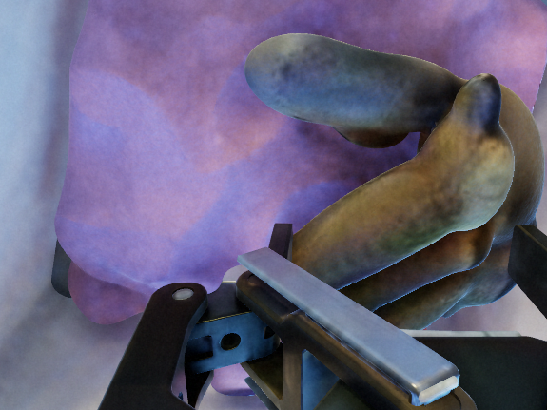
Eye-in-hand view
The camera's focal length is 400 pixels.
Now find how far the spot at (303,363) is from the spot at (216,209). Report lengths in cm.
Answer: 11.1 cm
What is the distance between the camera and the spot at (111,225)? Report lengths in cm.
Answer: 20.2 cm
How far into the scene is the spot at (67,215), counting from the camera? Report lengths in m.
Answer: 0.207 m
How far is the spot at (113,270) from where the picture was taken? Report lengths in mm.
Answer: 232 mm
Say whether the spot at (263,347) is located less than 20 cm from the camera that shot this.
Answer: Yes
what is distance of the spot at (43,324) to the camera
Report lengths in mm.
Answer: 280 mm
